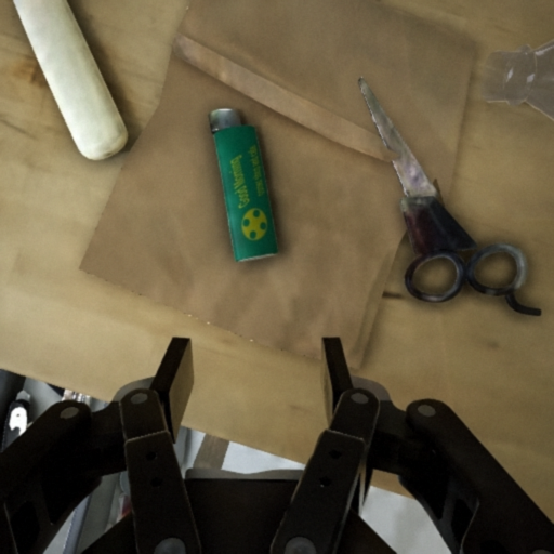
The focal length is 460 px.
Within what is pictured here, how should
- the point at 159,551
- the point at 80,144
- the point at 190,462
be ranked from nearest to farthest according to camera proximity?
the point at 159,551, the point at 80,144, the point at 190,462

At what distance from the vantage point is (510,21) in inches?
10.72

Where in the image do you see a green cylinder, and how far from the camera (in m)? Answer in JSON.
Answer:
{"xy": [235, 167], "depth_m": 0.250}

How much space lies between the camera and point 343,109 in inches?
10.48

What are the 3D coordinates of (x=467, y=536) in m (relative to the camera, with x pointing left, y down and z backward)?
(-0.040, 0.054, -0.095)

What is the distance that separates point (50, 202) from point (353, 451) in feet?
0.75

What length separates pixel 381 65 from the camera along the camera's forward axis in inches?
10.54

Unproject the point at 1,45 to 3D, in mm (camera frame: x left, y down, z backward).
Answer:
(162, -136, -268)

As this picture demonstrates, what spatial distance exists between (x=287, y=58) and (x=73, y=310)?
19.1cm

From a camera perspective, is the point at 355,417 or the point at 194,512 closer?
the point at 194,512

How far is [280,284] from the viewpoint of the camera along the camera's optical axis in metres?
0.26

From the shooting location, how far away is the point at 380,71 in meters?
0.27

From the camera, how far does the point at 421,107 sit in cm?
26.6

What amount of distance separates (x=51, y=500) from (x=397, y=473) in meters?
0.10

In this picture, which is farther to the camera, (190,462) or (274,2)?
(190,462)

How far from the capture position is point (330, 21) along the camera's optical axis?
269 mm

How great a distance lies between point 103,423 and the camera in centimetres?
13.6

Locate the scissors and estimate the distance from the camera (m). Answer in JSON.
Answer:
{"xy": [430, 231], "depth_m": 0.258}

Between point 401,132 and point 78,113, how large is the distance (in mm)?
182
